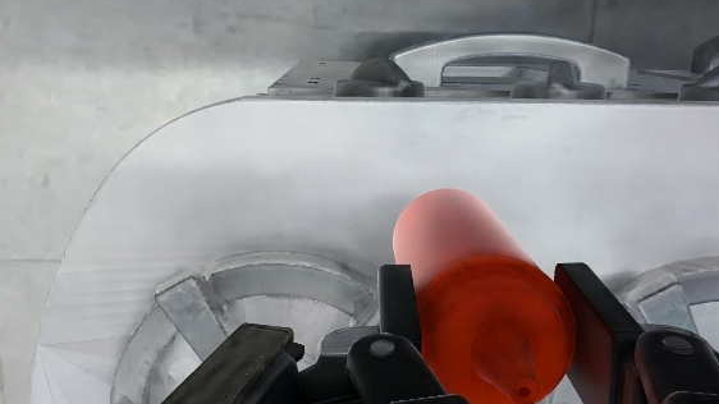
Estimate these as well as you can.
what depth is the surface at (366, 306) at 266mm
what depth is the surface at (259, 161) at 269mm
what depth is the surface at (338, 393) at 117mm
